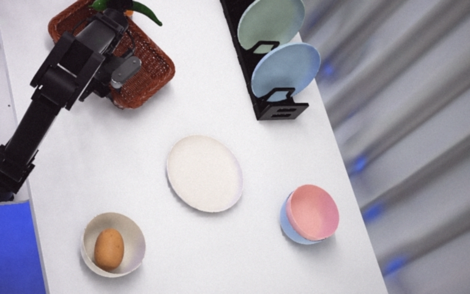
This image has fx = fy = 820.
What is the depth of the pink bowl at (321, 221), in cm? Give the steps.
Actual size ~ 14.1 cm
Edges: (292, 192), (333, 233)
Size in pixels = sqrt((333 - 292)**2 + (233 - 192)**2) = 58 px
Distance from the camera = focal length * actual size / size in pixels = 820 * 14.1 / 58 = 199.3 cm
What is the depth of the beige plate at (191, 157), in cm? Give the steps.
Actual size ~ 20.4 cm
Edges: (175, 143), (234, 203)
Size in pixels = sqrt((234 - 175)**2 + (203 - 143)**2) = 84 px
Distance from the camera = focal length * actual size / size in pixels = 820 * 20.4 / 84 = 199.1 cm
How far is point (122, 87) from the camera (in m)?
1.980
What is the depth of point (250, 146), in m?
2.099
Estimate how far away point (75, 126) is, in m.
1.885
